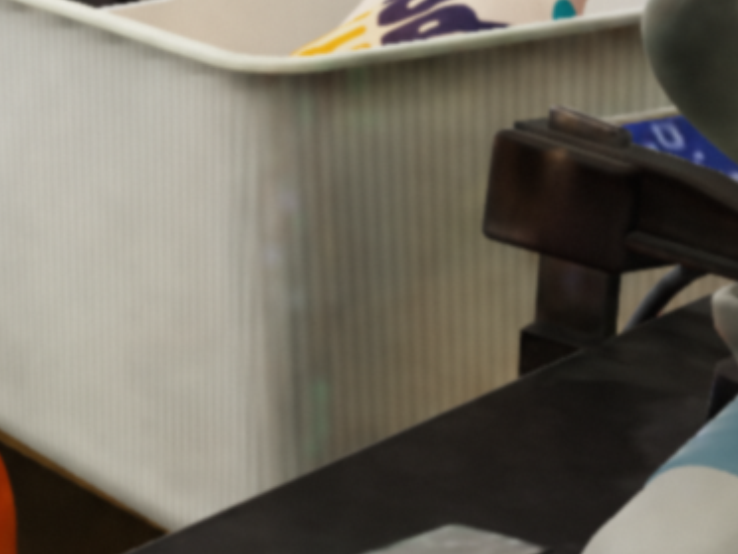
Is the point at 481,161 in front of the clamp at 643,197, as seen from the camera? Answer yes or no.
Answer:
no
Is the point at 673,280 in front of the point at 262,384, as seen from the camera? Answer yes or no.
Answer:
yes
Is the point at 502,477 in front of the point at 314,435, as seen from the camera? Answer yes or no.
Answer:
yes
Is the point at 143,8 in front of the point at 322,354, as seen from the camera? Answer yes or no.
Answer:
no
